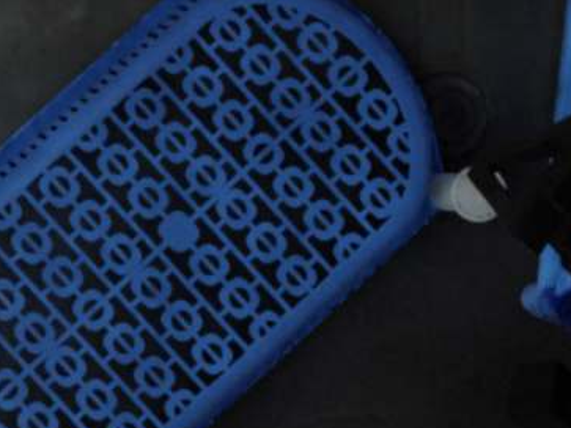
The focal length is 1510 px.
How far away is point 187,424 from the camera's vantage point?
84.3 cm

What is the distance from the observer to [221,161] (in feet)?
2.76

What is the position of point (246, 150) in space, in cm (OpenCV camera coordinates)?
(-2.2, -3.6, 84.2)

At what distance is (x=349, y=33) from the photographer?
850 millimetres

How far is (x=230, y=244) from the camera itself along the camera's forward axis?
33.16 inches

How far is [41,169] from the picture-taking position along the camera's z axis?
2.700 feet

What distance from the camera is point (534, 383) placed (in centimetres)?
66.7

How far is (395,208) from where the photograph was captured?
85.8 centimetres

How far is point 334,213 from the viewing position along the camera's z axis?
852mm

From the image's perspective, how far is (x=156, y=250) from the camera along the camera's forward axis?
0.83m
